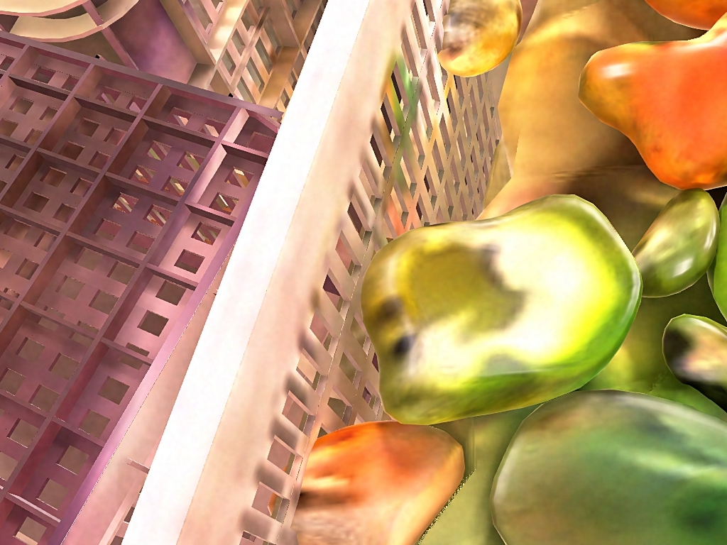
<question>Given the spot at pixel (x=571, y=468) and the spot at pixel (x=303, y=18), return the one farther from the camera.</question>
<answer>spot at pixel (x=303, y=18)</answer>
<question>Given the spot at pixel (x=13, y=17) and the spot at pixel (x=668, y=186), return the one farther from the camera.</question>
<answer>spot at pixel (x=13, y=17)</answer>
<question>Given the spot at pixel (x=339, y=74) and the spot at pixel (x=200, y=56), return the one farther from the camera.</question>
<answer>spot at pixel (x=200, y=56)</answer>
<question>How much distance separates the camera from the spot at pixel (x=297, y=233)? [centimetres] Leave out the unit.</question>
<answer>28.0</answer>
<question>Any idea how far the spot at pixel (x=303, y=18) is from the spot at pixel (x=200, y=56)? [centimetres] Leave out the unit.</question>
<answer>13.3</answer>
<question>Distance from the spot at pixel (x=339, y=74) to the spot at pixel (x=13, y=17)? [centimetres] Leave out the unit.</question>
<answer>20.4</answer>
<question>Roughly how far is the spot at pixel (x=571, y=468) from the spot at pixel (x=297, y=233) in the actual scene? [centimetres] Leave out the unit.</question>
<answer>12.7</answer>
